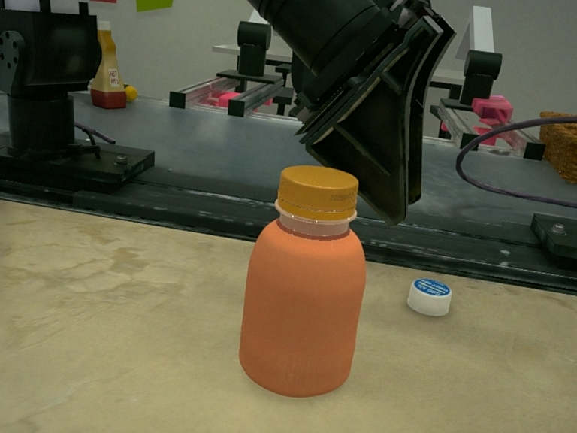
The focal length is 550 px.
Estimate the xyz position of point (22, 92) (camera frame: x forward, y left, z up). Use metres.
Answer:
(0.524, 0.252, 0.117)

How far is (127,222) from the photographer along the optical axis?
0.495 metres

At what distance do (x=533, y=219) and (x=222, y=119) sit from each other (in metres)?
0.565

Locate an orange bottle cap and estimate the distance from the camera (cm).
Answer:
(311, 193), 26.2 cm

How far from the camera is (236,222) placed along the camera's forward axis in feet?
1.720

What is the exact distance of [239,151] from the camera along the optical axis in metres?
0.774

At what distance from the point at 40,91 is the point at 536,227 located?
0.505m

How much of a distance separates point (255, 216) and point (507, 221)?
0.931 feet

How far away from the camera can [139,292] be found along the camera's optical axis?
0.381m

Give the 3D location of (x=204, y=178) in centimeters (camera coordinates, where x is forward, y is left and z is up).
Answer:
(63.3, 9.6, 4.3)

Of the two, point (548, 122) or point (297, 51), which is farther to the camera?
point (548, 122)

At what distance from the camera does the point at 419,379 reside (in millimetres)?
324

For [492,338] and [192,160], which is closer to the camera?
[492,338]

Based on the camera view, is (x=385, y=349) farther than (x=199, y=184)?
No

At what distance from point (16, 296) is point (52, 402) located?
113 mm

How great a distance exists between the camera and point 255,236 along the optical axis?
53.5 cm

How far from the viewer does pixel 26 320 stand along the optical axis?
333 millimetres

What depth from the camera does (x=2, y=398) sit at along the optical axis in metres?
0.269
